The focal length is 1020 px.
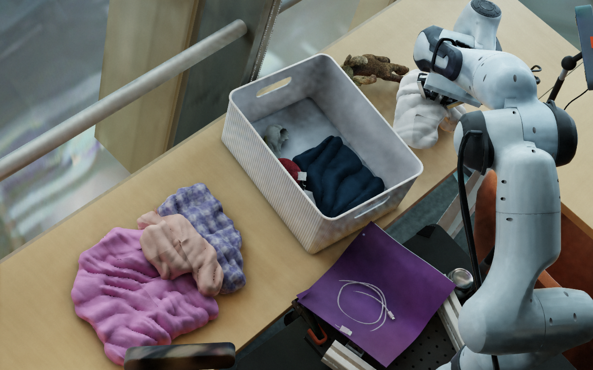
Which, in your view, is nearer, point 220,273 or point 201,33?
point 220,273

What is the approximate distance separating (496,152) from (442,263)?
562mm

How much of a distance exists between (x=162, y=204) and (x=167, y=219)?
62 millimetres

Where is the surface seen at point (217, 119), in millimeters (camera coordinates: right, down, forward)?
(-185, -153, 2388)

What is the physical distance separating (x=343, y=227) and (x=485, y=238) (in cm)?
53.6

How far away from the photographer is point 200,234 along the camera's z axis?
7.090 ft

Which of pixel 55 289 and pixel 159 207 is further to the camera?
pixel 159 207

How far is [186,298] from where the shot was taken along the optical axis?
2.071 meters

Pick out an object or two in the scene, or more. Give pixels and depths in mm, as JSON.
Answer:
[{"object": "pink cloth", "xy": [135, 297], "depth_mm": 2035}, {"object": "white basket", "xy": [311, 98], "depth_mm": 2481}, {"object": "purple sheet", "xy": [382, 262], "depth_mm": 2201}, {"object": "white cable", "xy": [391, 315], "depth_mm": 2145}, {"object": "light peach cloth", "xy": [182, 246], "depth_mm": 2081}, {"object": "brown plush toy", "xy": [384, 69], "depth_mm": 2489}]

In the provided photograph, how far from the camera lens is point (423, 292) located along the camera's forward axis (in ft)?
7.134

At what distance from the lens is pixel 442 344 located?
2164 millimetres

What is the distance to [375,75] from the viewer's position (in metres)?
2.481

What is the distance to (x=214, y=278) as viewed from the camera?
6.834ft

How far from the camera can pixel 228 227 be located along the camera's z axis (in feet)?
7.202

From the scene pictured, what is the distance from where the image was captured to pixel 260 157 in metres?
2.228

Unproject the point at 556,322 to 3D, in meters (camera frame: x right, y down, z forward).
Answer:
(0.442, 0.234, 1.738)

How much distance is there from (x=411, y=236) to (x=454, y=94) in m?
1.061

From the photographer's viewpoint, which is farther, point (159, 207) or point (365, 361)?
point (159, 207)
